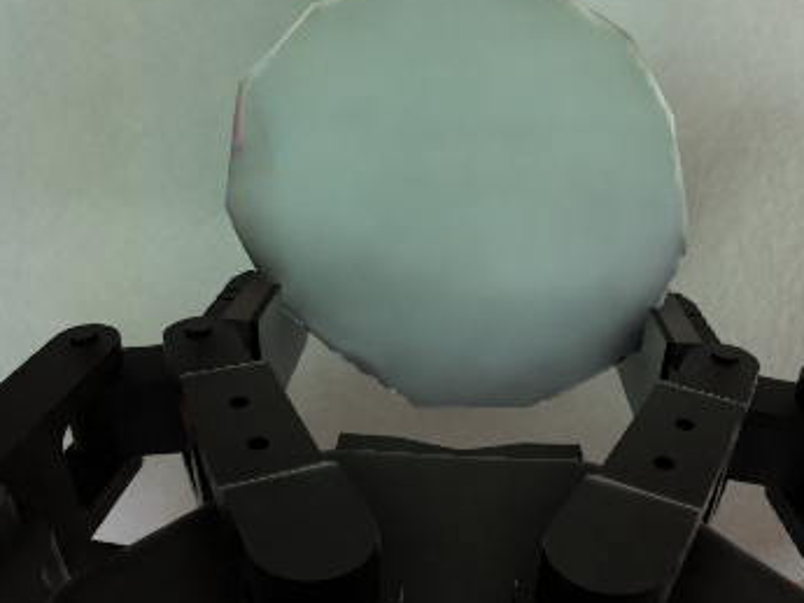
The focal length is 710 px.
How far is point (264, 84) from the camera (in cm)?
11.9
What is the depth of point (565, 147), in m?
0.12
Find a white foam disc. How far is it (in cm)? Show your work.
Position in the image: (441, 264)
Opposite edges: (268, 282), (659, 87)
Size in the image = √((659 − 268)² + (282 − 87)²) = 437 px
Physical size ≈ 7.9 cm
Distance = focal length × physical size ÷ size in the image = 710 × 7.9 ÷ 437 = 12.8 cm
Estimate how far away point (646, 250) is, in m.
0.13
